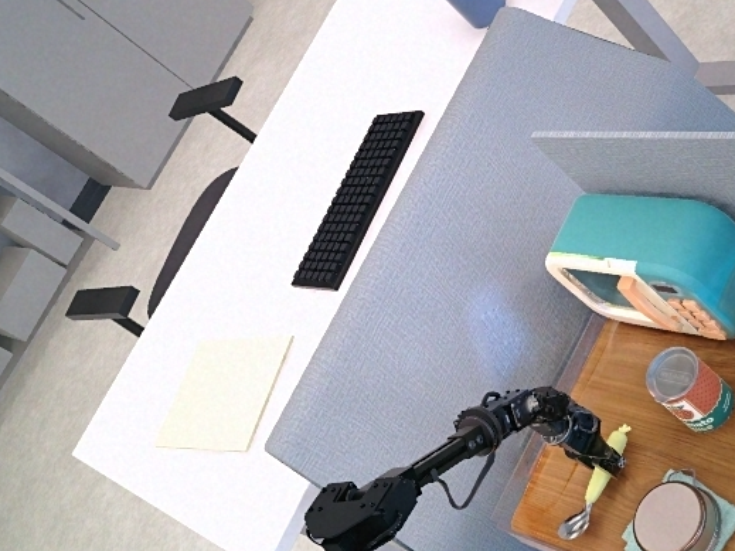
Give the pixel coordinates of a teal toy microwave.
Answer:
(640, 254)

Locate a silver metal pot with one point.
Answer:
(681,517)

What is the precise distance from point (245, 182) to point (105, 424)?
0.558 meters

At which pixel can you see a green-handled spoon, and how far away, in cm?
[568,530], 127.8 cm

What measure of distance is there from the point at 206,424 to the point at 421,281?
563 millimetres

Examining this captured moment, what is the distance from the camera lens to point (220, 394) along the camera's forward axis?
1.939 m

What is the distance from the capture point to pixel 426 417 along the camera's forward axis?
4.890 feet

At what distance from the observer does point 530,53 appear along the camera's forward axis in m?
1.641

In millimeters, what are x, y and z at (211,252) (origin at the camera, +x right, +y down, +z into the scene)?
(-311, -45, 2257)

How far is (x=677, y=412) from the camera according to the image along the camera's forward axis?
3.993 feet

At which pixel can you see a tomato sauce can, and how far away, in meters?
(691, 401), 1.195 meters

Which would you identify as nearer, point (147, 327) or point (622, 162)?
point (622, 162)

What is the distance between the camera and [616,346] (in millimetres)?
1403

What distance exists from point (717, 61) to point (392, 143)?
100.2 centimetres

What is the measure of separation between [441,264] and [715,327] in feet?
1.419

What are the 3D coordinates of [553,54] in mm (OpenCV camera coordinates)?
(273, -325, 1636)

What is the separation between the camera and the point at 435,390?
1501mm

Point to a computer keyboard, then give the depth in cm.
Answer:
(357,203), 192.7 cm

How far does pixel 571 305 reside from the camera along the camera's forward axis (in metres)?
1.507

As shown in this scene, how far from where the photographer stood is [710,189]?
121.6 cm

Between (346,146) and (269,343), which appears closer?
(269,343)

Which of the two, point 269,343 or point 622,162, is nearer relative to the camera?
point 622,162
